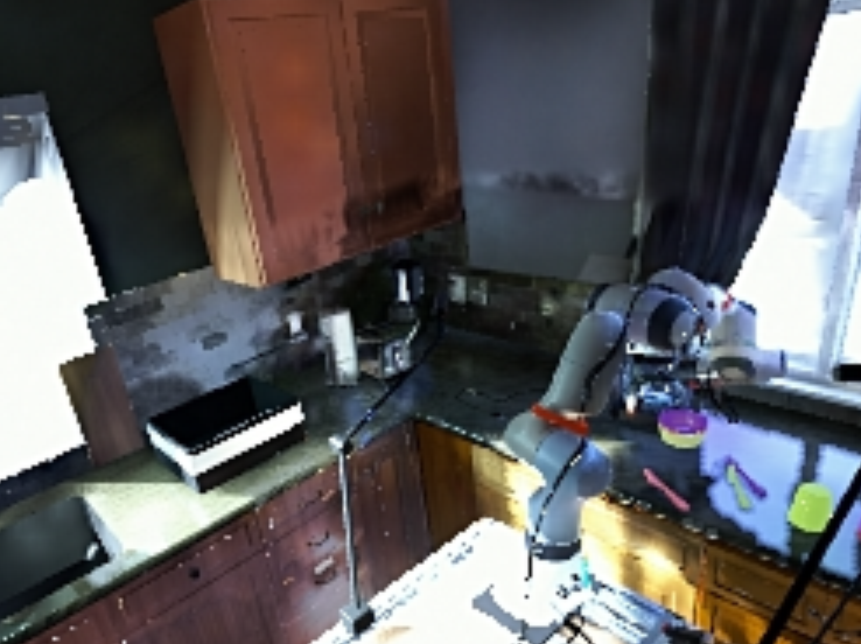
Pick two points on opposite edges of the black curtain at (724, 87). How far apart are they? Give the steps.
Real size ≈ 37.9 cm
Opposite edges: (648, 65), (797, 110)
Size in the image = √((797 − 648)² + (110 − 65)²) = 156 px
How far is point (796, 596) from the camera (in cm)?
84.5
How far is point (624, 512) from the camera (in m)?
1.566
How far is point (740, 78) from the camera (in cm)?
153.7
